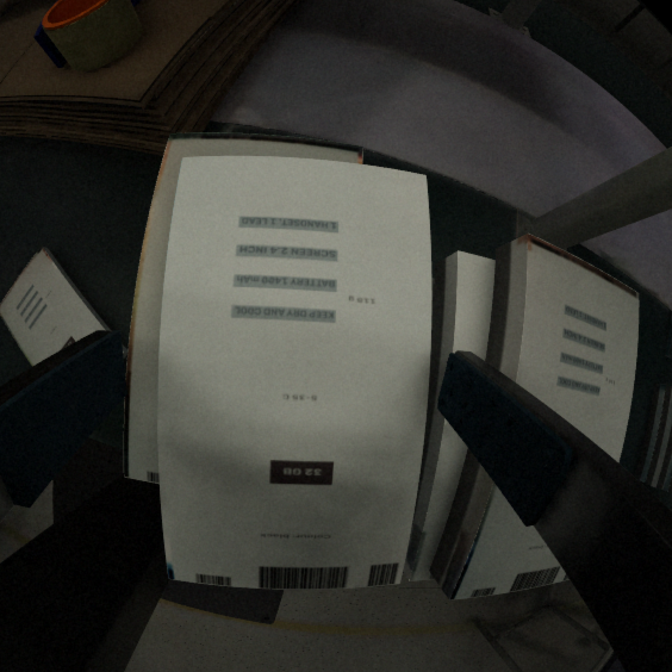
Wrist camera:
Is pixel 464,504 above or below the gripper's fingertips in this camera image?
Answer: below
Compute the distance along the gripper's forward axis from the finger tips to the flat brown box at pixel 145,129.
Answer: about 214 mm
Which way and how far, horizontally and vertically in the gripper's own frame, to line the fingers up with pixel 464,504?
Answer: right by 74 mm, then down by 63 mm
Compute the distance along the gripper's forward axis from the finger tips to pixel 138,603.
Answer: about 98 mm
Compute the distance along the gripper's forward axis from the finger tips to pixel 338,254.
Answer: about 22 mm
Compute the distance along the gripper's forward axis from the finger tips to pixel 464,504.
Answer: about 6 mm
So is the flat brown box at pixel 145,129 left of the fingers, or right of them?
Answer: left
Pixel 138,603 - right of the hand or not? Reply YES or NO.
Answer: NO
